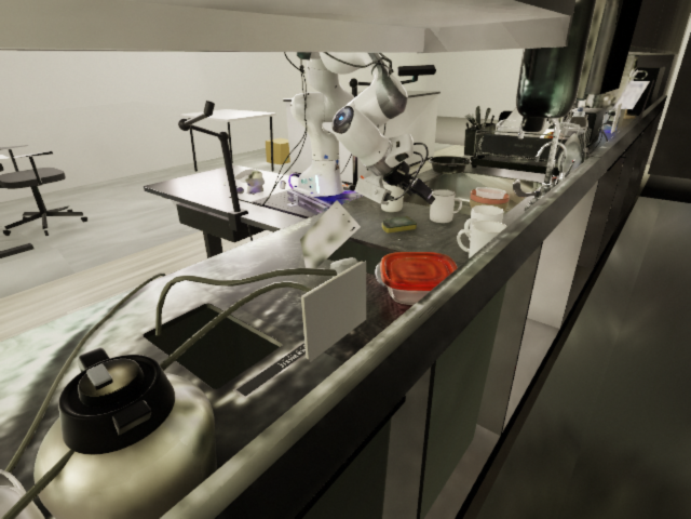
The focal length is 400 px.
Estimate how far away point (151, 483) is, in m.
0.36
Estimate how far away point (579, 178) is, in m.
1.26
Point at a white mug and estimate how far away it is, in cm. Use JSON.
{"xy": [445, 215], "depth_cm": 120.0}
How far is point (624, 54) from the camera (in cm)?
133.8
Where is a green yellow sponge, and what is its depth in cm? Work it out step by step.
Position in the image: (406, 221)
Endpoints: (382, 226), (415, 221)
Size in pixels = sqrt((415 - 382)^2 + (226 - 221)^2) = 33 px
Actual size ≈ 10.0 cm
Depth = focal length * actual size / size in pixels = 400 * 10.0 / 33 = 121.2 cm
